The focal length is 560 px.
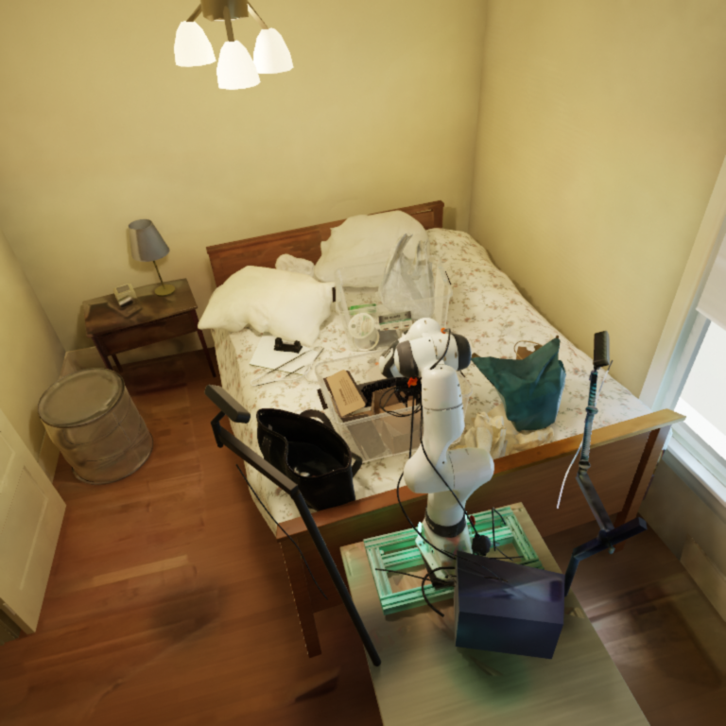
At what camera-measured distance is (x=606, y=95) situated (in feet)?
7.747

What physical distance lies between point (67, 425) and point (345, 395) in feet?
5.247

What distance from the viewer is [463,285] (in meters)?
3.058

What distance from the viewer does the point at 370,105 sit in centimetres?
325.4

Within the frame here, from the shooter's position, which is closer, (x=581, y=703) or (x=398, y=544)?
(x=581, y=703)

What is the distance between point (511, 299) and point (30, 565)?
8.658 feet

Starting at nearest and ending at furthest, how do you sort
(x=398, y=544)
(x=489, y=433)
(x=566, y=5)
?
(x=398, y=544) < (x=489, y=433) < (x=566, y=5)

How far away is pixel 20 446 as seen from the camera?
2657 mm

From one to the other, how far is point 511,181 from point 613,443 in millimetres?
1781

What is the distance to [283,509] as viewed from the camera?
6.631ft

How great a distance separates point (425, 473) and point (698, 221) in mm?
1458

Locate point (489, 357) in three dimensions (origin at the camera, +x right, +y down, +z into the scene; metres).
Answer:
(0.506, -0.021, 2.235)

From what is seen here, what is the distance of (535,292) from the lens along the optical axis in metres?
3.265

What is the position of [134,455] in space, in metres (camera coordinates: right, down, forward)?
(-1.286, 0.519, 3.137)

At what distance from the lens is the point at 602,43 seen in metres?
2.316

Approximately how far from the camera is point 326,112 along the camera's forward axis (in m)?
3.219

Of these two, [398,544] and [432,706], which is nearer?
[432,706]
